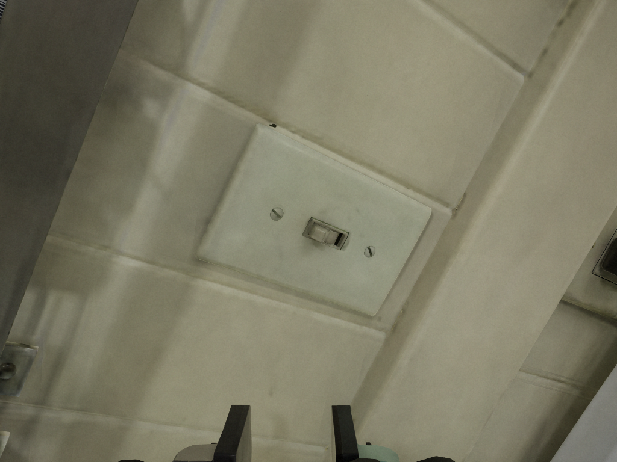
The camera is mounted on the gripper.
How far away does point (575, 225) sit from the point where this was shot? Answer: 31.9 centimetres.
camera to point (161, 183) distance pls Answer: 23.2 centimetres.
Tell me how far it is between point (161, 183) and point (575, 225). Answer: 24.4 centimetres.
Please identify which of point (410, 435) and point (559, 368) is nearest the camera. Answer: Point (410, 435).
Please tell me the depth of point (519, 320) as seen from the camera. Answer: 33.0 centimetres.
